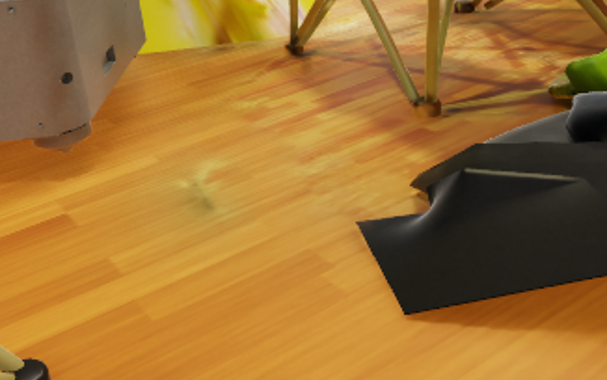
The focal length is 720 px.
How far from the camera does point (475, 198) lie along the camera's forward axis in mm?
706

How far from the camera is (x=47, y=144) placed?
951 millimetres

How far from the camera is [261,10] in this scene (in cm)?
143.0

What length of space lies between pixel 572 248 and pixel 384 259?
176mm

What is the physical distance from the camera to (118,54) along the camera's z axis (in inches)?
44.62

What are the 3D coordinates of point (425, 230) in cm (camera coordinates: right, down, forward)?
(11.9, 3.8, 72.0)

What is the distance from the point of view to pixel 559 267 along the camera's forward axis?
609 mm

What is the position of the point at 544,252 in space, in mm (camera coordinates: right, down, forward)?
(203, 52, 627)

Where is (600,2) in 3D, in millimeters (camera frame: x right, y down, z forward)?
(504, -320, 1236)

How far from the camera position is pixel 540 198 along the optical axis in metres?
0.672

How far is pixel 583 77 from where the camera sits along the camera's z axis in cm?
92.0

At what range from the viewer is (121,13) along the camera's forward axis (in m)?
1.174

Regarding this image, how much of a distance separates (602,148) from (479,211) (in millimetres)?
156

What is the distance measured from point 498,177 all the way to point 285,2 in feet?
2.781

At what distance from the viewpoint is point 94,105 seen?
98.9 centimetres
